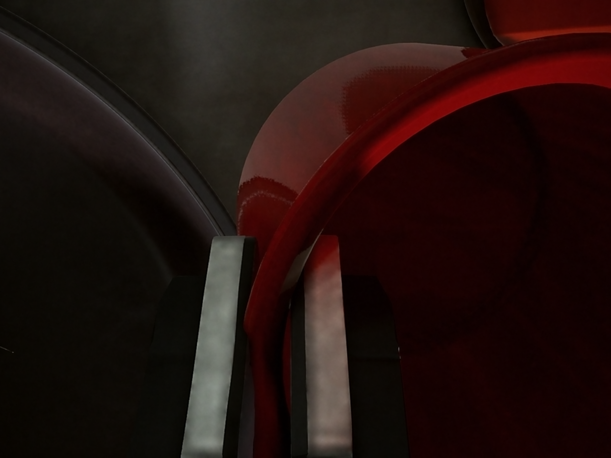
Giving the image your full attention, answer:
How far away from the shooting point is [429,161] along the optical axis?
0.558ft

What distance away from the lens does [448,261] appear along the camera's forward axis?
179mm

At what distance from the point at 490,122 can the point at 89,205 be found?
0.155m

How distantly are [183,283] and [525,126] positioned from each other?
0.339ft

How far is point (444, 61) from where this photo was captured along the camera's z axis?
0.373 feet

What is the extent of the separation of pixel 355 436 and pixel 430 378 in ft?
0.292

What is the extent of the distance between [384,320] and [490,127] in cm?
8.8

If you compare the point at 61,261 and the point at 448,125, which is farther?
the point at 61,261

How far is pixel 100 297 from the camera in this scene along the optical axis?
0.894 ft

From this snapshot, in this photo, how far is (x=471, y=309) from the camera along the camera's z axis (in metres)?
0.185

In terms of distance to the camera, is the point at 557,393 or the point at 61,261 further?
the point at 61,261

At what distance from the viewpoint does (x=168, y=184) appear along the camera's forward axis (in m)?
0.234

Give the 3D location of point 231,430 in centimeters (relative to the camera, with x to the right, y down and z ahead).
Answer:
(-0.9, 2.3, 8.2)

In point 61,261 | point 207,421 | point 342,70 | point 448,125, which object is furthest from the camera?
point 61,261

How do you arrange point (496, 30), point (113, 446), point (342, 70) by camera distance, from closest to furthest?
point (342, 70), point (496, 30), point (113, 446)

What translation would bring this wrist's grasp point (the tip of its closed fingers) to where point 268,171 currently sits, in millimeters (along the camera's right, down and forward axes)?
(-2, -19, 17)

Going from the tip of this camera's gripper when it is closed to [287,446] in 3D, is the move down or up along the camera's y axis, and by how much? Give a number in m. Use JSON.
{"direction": "down", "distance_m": 0.023}

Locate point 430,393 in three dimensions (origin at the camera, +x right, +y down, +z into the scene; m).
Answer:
(0.029, 0.038, 0.165)

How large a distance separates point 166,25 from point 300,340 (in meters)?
0.186

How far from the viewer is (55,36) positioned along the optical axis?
24.4 cm

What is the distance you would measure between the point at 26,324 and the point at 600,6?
224mm

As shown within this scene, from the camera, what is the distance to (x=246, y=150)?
0.875ft

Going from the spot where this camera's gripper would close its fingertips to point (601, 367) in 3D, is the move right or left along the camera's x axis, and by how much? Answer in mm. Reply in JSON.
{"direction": "right", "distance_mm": 66}

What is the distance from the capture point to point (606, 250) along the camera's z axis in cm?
15.4

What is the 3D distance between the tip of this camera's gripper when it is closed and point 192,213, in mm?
128

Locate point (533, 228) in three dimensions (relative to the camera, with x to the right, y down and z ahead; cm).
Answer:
(5.8, 0.0, 18.0)

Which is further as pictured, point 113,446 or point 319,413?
point 113,446
